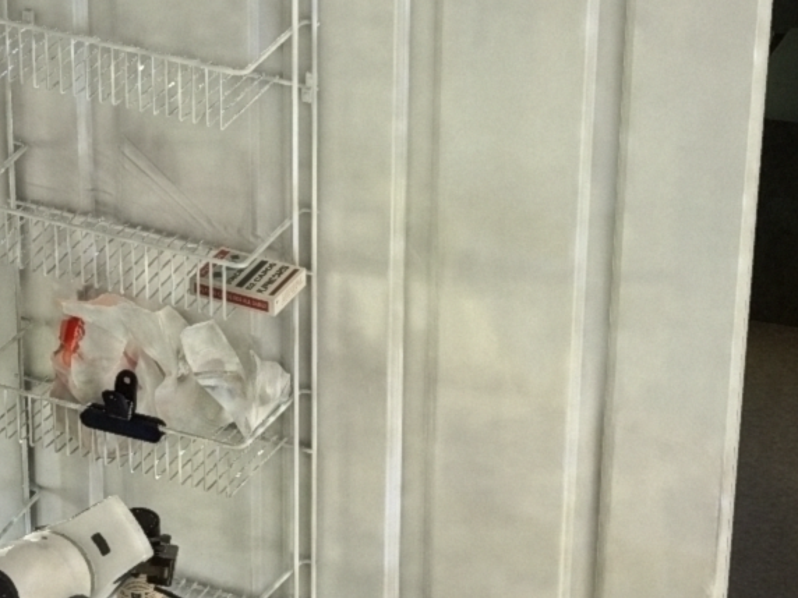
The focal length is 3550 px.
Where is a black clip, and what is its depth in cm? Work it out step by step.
Position in the image: (122, 424)
Endpoints: (102, 392), (155, 443)
Size in the image = sqrt((155 - 102)**2 + (443 - 392)**2) = 74 px
Actual size ~ 7.0 cm
Depth = focal length * actual size / size in the image = 3550 * 7.0 / 74 = 335.8 cm
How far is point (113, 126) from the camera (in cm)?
329.8
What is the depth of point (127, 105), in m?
3.120
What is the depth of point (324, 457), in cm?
336.9
